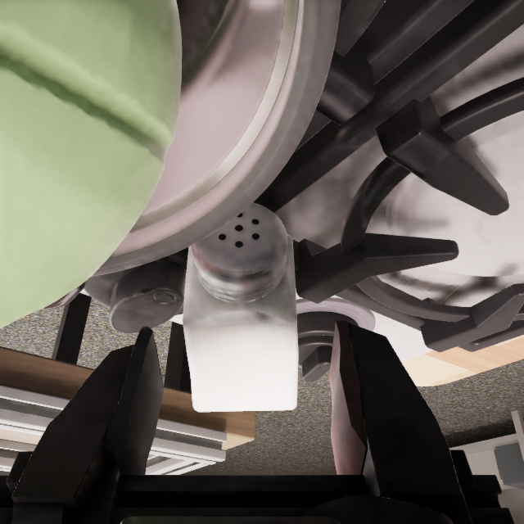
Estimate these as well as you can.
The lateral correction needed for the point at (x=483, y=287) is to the right.
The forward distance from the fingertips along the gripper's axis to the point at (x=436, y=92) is 1.1 inches.
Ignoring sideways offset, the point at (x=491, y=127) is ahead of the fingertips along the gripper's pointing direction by 1.1 inches.
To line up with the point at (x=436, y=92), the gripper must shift right.
